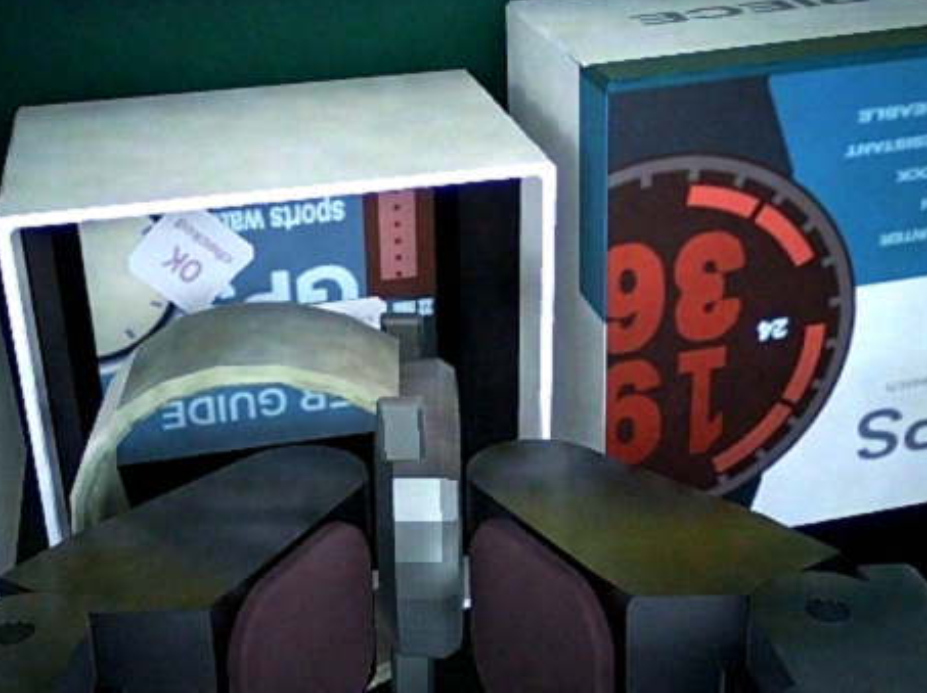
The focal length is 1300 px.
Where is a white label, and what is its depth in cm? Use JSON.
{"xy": [187, 256], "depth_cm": 27.8}
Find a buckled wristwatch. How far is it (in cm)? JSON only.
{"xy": [252, 348], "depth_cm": 18.3}
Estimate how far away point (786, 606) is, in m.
0.150
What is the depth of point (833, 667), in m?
0.138
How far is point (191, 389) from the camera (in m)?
0.180
